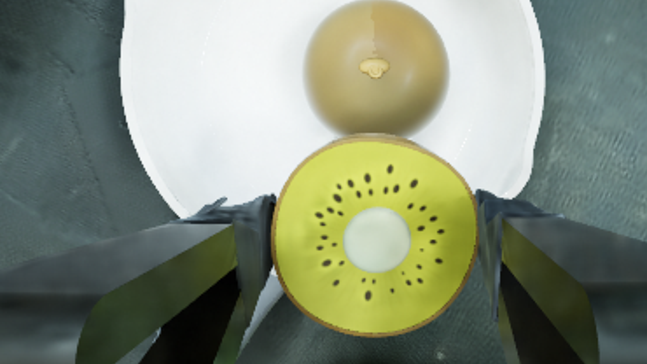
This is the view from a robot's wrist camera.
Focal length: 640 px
Point (243,28) sits deeper in the scene than point (453,203), by 0.070 meters.
Seen from the camera, the kiwi at (382,242) lies at a depth of 0.139 meters.
The image puts the round brown fruit at (387,48) at a depth of 0.172 meters.
The camera is separated from point (215,315) by 0.124 meters.
Of point (175,310) and point (509,74), the camera is closer to point (175,310).
Point (292,212) lies at roughly 0.139 meters from the camera.
Point (247,350) has a depth from the camera of 0.221 meters.
The actual distance between the kiwi at (382,242) and the round brown fruit at (387,48) is close to 0.060 meters.
